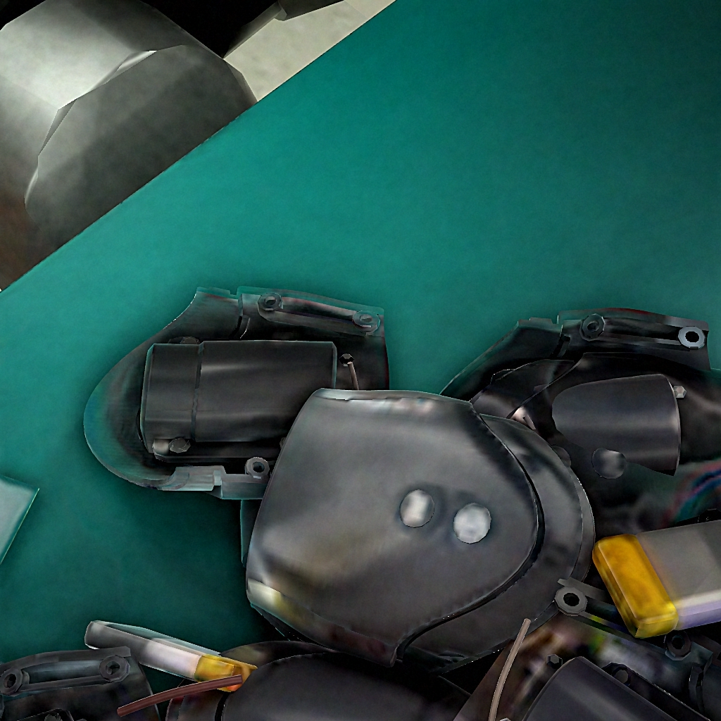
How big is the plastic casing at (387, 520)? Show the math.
True span: about 5.8 cm
Edge pixels: (268, 481), (559, 578)
Apparent span = sqrt((559 - 268)^2 + (578 - 481)^2) = 307 px
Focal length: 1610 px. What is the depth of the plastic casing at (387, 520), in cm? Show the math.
Depth = focal length * true span / apparent span = 1610 * 5.8 / 307 = 30.4 cm
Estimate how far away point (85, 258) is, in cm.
37.0
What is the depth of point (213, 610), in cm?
33.1
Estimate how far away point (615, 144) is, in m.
0.385
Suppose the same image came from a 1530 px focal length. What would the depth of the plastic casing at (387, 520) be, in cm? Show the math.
Depth = focal length * true span / apparent span = 1530 * 5.8 / 307 = 28.9 cm
